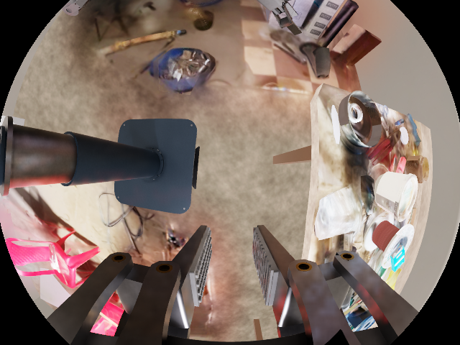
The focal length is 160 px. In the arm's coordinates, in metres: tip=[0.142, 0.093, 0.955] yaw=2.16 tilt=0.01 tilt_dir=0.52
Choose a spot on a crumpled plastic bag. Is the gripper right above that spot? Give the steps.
Crumpled plastic bag: at (337, 203)
Where the gripper would land: (230, 176)
Error right in the image ~ 0.207 m
Error up in the image ~ -0.016 m
Image right, in the arm's axes = (cos(yaw), sin(yaw)) = (cos(2.16), sin(2.16)) = (-0.556, 0.831)
Image up, in the arm's axes = (-sin(yaw), cos(yaw)) = (-0.831, -0.556)
Move = error right * image right + error up * image up = 0.207 * (-0.556, 0.831) + (-0.016) * (-0.831, -0.556) = (-0.102, 0.181) m
Target = tip + move = (0.142, 0.093) + (-0.102, 0.181) = (0.040, 0.274) m
Length of the move = sqrt((-0.102)**2 + 0.181**2) = 0.208 m
Lined up (within 0.02 m)? 0.208 >= 0.02, so no
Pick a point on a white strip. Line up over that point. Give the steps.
White strip: at (334, 117)
Where the gripper would land: (230, 176)
Error right in the image ~ 0.233 m
Error up in the image ~ 0.168 m
Image right, in the arm's axes = (cos(yaw), sin(yaw)) = (cos(2.16), sin(2.16)) = (-0.556, 0.831)
Image up, in the arm's axes = (-sin(yaw), cos(yaw)) = (-0.831, -0.556)
Move = error right * image right + error up * image up = 0.233 * (-0.556, 0.831) + 0.168 * (-0.831, -0.556) = (-0.269, 0.100) m
Target = tip + move = (0.142, 0.093) + (-0.269, 0.100) = (-0.127, 0.193) m
Length of the move = sqrt((-0.269)**2 + 0.100**2) = 0.287 m
Lined up before the move (within 0.02 m)? 0.287 >= 0.02, so no
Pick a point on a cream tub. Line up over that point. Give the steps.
Cream tub: at (384, 190)
Where the gripper would land: (230, 176)
Error right in the image ~ 0.364 m
Error up in the image ~ 0.002 m
Image right, in the arm's axes = (cos(yaw), sin(yaw)) = (cos(2.16), sin(2.16)) = (-0.556, 0.831)
Image up, in the arm's axes = (-sin(yaw), cos(yaw)) = (-0.831, -0.556)
Move = error right * image right + error up * image up = 0.364 * (-0.556, 0.831) + 0.002 * (-0.831, -0.556) = (-0.204, 0.301) m
Target = tip + move = (0.142, 0.093) + (-0.204, 0.301) = (-0.062, 0.394) m
Length of the move = sqrt((-0.204)**2 + 0.301**2) = 0.364 m
Lined up before the move (within 0.02 m)? 0.364 >= 0.02, so no
